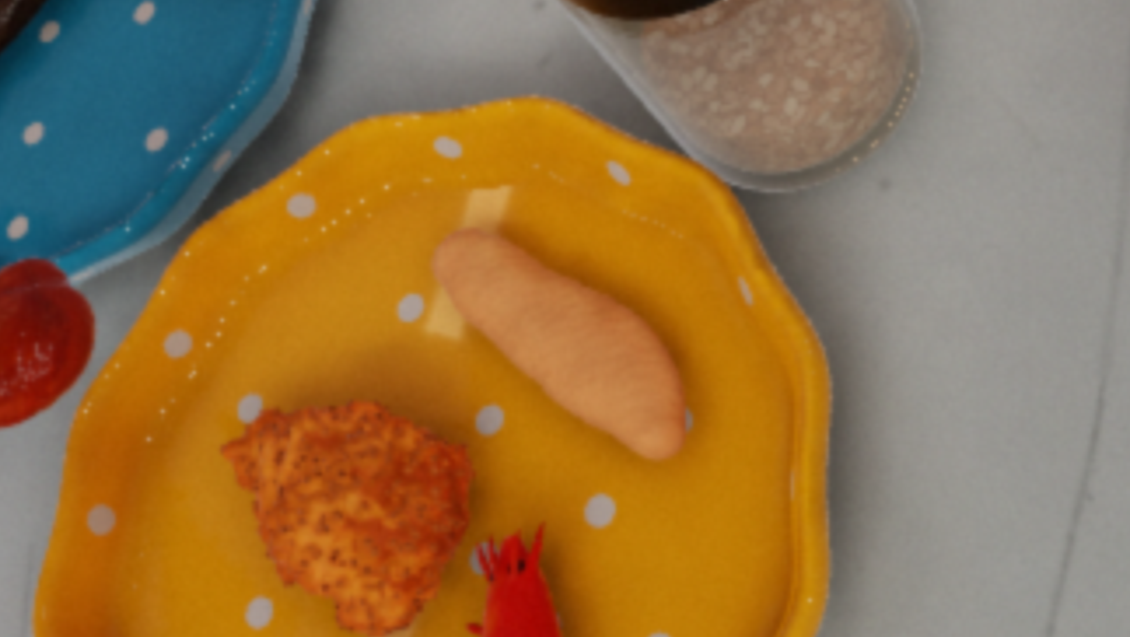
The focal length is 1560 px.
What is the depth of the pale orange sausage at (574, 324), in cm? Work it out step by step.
Real size ≈ 2.4 cm
Endpoints: (535, 380), (597, 293)
Size in the image = sqrt((597 - 535)^2 + (380 - 293)^2) = 107 px
Distance from the camera = focal length * real size / size in the image = 1560 * 2.4 / 107 = 35.0 cm
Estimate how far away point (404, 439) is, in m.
0.34
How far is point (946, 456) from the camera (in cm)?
32.9
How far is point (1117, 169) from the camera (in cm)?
34.1
